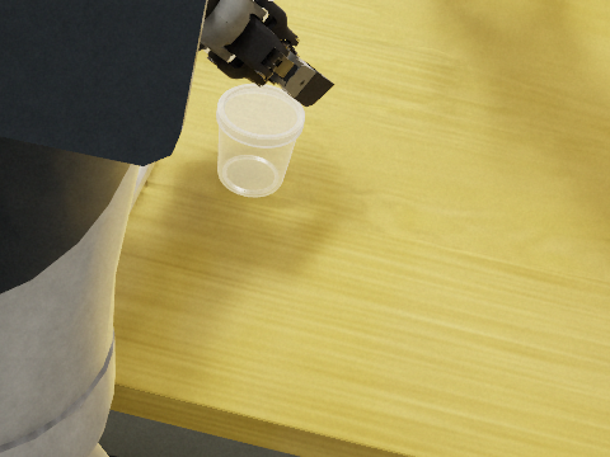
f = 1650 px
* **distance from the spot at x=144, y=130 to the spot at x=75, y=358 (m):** 0.26
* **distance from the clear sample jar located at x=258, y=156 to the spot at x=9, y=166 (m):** 0.49
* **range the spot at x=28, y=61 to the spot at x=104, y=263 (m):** 0.25
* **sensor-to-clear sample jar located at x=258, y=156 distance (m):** 1.06
